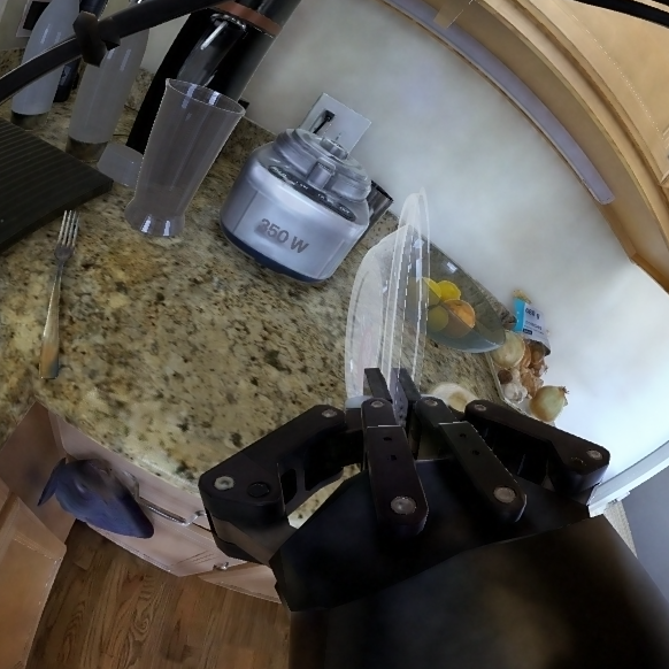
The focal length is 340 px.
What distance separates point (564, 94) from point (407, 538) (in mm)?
615

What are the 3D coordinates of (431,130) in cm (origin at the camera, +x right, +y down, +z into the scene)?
(20.2, -42.9, 60.5)

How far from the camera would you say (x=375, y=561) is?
0.059 m

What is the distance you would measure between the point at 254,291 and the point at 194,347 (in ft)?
0.442

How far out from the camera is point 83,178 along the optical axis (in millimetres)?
332

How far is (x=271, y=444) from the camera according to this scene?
0.097 m

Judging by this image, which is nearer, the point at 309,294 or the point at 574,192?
the point at 309,294

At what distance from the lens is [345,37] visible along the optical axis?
0.502m

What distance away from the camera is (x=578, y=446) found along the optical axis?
87mm

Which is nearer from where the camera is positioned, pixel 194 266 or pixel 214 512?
pixel 214 512

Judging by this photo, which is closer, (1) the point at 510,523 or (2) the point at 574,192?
(1) the point at 510,523

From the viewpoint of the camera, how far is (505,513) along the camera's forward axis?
0.063 m

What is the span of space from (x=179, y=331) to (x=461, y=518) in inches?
12.31

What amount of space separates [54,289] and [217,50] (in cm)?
41.6

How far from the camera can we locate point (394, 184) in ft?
2.267

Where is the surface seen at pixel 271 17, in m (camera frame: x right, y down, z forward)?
(-0.089, -0.450, 0.328)

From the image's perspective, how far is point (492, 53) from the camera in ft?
1.359
